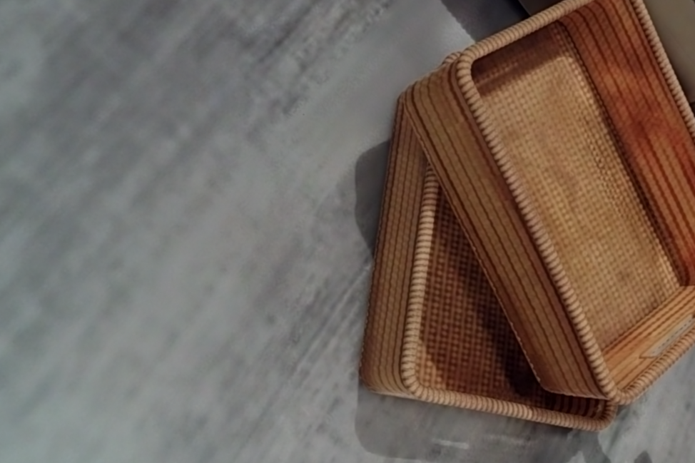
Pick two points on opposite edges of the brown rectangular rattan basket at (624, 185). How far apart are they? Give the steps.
Actual span ≈ 39.8 cm
Edge pixels: (509, 27), (674, 363)
Span in pixels = √((674 - 509)² + (363 - 27)²) = 374 px
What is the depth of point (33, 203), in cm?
93.1
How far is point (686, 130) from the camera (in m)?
1.135
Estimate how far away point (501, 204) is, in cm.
98.7
